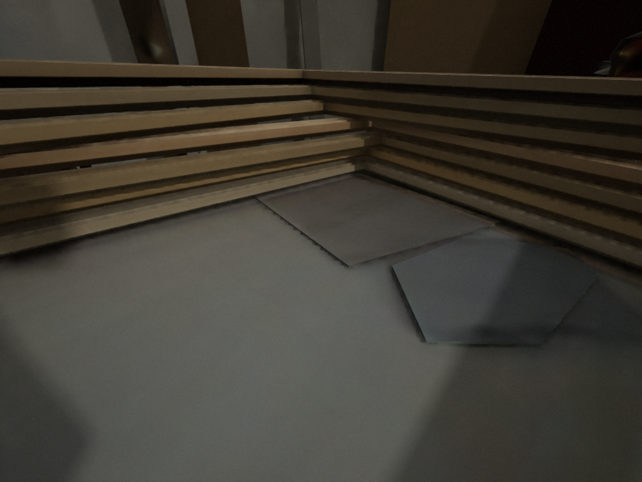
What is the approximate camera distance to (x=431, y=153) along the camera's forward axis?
25.2 centimetres

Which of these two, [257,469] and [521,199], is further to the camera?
[521,199]

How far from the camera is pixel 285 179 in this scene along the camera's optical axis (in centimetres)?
25.3

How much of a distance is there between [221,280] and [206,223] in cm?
7.5

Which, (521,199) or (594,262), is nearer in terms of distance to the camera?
(594,262)

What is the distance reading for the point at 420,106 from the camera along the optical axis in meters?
0.238

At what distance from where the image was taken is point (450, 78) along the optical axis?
0.204 metres

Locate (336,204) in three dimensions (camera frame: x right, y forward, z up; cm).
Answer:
(1.4, 24.2, 3.3)

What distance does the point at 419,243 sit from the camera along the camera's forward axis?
0.188m

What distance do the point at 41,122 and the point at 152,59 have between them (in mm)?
1045

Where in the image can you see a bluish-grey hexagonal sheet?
(525, 285)

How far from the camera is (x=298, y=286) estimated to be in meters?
0.151

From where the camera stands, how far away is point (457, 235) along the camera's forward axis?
20.1 centimetres

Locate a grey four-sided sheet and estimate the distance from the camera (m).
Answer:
(360, 233), 0.198 m

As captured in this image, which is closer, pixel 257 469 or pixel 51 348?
pixel 257 469

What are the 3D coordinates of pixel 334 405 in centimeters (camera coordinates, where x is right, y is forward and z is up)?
(0.5, 9.8, -5.9)

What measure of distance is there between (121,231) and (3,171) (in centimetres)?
6.5

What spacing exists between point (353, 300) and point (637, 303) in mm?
153

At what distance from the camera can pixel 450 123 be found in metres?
0.222
